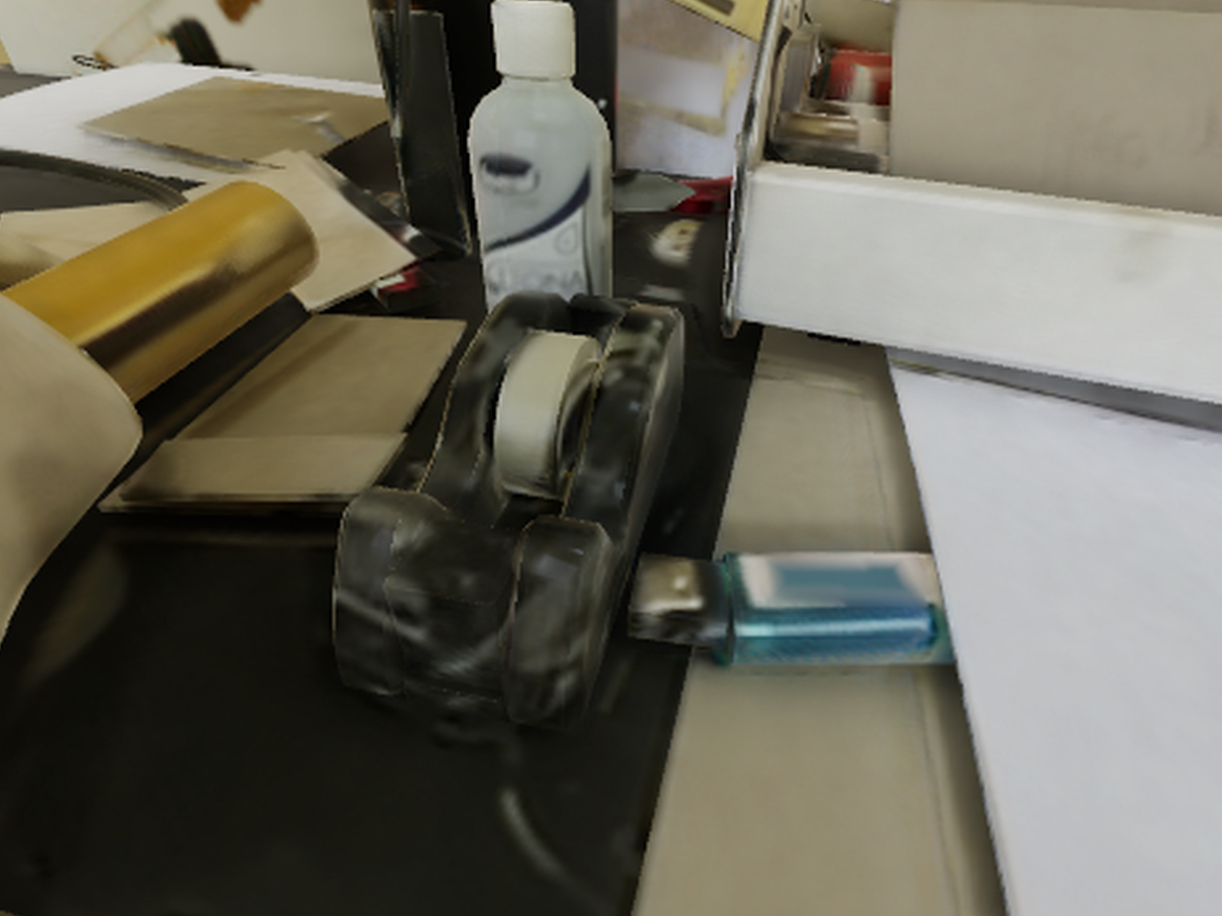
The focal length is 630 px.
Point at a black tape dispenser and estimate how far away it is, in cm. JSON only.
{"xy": [468, 592], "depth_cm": 9.7}
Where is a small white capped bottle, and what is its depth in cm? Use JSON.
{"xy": [521, 151], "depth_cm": 16.9}
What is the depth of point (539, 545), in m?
0.100
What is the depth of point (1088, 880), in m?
0.083
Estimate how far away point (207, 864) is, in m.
0.090
